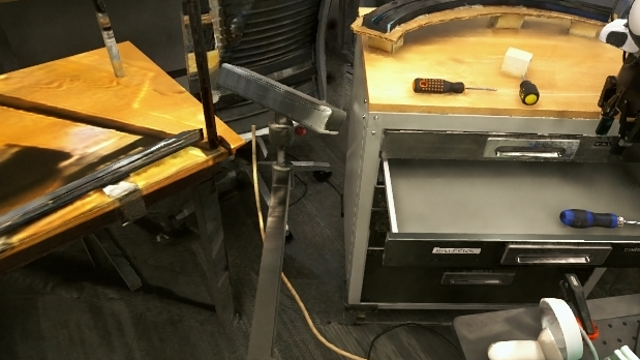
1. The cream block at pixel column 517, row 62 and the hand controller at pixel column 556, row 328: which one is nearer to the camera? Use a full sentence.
Between the cream block at pixel column 517, row 62 and the hand controller at pixel column 556, row 328, the one that comes first in depth is the hand controller.
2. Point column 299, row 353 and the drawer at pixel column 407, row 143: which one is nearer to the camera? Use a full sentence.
Between point column 299, row 353 and the drawer at pixel column 407, row 143, the one that comes first in depth is the drawer at pixel column 407, row 143.
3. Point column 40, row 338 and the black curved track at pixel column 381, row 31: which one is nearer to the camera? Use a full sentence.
Between point column 40, row 338 and the black curved track at pixel column 381, row 31, the one that comes first in depth is the black curved track at pixel column 381, row 31.
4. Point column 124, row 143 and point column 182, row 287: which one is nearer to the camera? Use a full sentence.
Between point column 124, row 143 and point column 182, row 287, the one that comes first in depth is point column 124, row 143.
